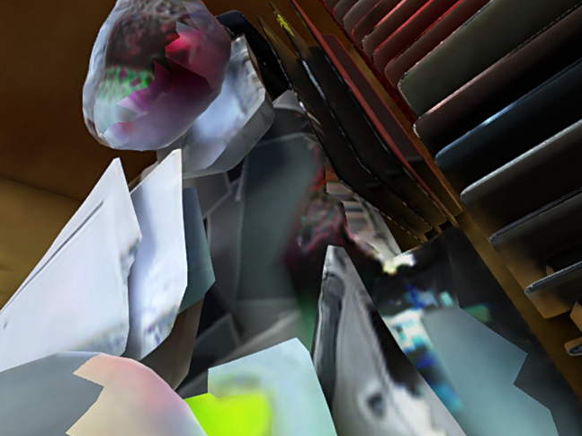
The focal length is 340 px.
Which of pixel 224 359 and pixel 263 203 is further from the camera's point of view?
pixel 263 203

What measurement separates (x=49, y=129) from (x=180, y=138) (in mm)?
179

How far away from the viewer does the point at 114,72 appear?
14.8cm

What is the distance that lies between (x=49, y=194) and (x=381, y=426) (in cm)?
38.7

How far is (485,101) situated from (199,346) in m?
0.180

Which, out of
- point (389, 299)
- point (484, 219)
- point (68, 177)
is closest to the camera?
point (484, 219)

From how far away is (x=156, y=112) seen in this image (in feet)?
0.499

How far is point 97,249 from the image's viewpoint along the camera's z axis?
14.2cm

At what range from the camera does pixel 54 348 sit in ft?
0.478

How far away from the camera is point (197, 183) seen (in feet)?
0.828

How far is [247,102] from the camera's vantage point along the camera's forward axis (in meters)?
0.167

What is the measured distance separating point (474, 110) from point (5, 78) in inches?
12.42

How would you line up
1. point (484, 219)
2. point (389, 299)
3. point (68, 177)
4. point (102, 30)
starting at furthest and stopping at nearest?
point (68, 177)
point (102, 30)
point (389, 299)
point (484, 219)

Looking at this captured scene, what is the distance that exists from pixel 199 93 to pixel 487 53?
11.9cm

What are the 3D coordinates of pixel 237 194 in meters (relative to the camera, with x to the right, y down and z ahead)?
(-0.035, -0.016, 0.217)

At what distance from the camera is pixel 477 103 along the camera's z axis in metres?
0.109

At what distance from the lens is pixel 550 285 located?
0.080 m

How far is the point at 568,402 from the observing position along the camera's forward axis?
11.7 cm

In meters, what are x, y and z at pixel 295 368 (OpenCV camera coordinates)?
(0.001, 0.041, 0.093)

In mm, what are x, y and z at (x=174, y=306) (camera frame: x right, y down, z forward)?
(-40, 30, 116)

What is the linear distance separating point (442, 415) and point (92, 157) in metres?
0.356

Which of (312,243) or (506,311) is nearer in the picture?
(506,311)

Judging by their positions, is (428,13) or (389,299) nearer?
(428,13)
